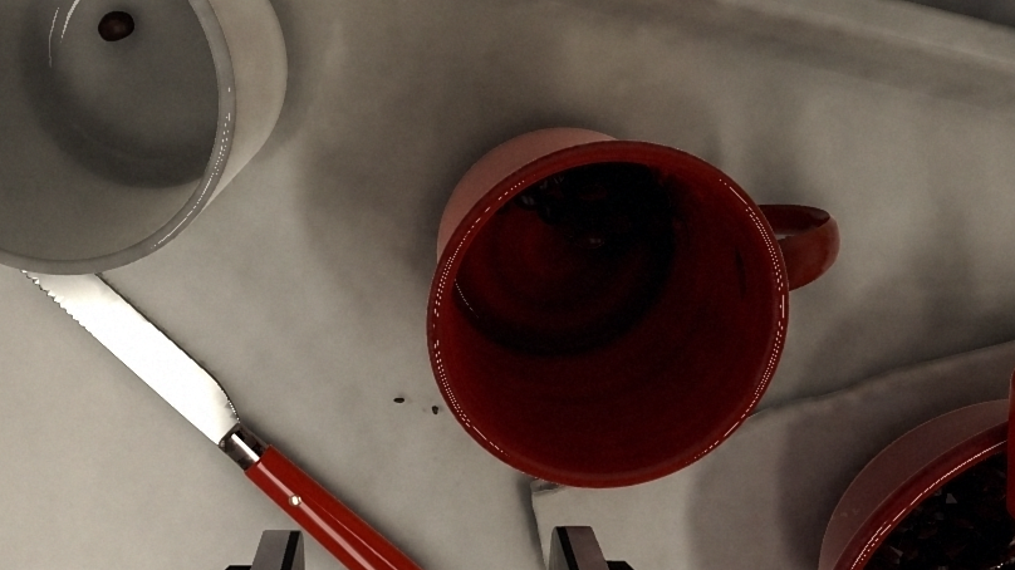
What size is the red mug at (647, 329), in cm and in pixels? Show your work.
Actual span ≈ 9.3 cm
Endpoints: (437, 240), (769, 382)
Span in pixels = √((769 - 437)² + (382 - 240)²) = 361 px
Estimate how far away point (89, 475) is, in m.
0.325
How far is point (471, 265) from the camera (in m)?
0.299
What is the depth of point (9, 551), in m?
0.335
